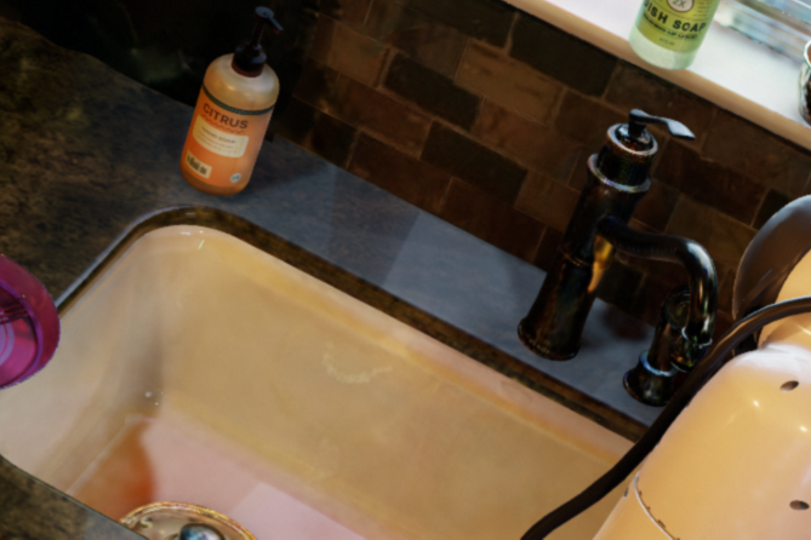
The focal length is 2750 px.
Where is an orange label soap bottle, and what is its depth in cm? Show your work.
Pixel: (228, 168)
Opposite edges: (192, 115), (263, 137)
Span in the image = sqrt((263 - 192)^2 + (137 - 115)^2) = 74 px
Real span ≈ 6.7 cm
Distance from the camera = focal length * real span / span in the image = 2750 * 6.7 / 74 = 249.0 cm
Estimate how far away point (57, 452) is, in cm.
241.5
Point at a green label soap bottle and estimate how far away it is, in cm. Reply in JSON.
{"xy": [667, 28], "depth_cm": 233.4}
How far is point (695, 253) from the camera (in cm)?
217.8
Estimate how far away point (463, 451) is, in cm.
248.1
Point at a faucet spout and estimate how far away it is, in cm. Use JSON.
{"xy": [703, 286], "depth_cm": 215.8}
